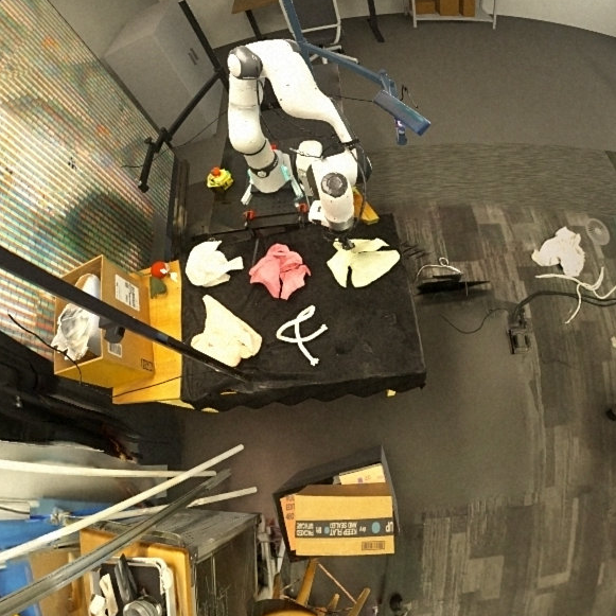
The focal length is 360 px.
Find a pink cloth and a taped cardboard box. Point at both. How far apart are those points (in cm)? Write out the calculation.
Pink cloth: at (265, 270), depth: about 123.0 cm
Taped cardboard box: at (327, 516), depth: about 109.8 cm
Gap across the image: about 86.3 cm
Depth gap = 123.0 - 109.8 = 13.2 cm
Distance = sqrt(gap across the image^2 + depth gap^2) = sqrt(86.3^2 + 13.2^2) = 87.3 cm
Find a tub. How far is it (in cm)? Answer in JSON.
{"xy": [138, 596], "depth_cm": 98.4}
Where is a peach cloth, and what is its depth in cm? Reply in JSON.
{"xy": [228, 333], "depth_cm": 125.0}
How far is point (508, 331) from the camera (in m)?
1.77
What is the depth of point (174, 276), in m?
1.45
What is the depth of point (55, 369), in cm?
112.6
